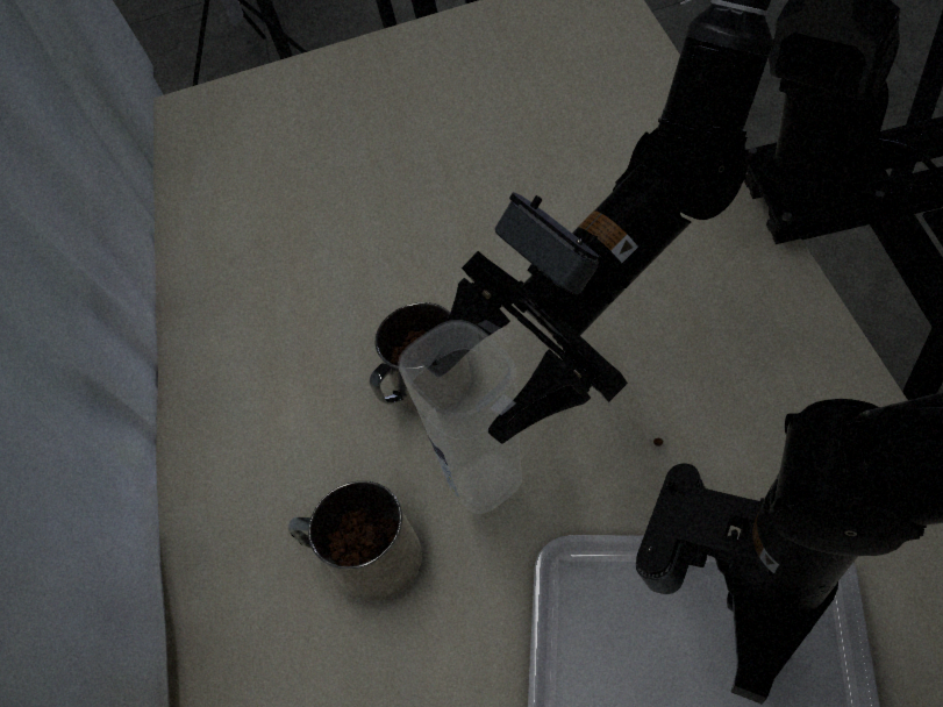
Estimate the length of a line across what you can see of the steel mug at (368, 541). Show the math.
Real size ≈ 10.7 cm
Edge pixels: (324, 497), (410, 583)
Apparent size = sqrt((410 - 324)^2 + (583 - 497)^2) = 122 px
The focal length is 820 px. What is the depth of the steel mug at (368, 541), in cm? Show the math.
Distance from the camera = focal length * real size / apparent size = 820 * 10.7 / 122 = 71.9 cm
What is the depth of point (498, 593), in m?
0.711
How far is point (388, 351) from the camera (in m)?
0.820
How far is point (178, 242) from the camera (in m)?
1.031
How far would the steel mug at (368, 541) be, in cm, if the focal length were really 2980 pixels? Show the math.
Distance from the camera = focal length * real size / apparent size = 2980 * 10.7 / 122 = 261.4 cm
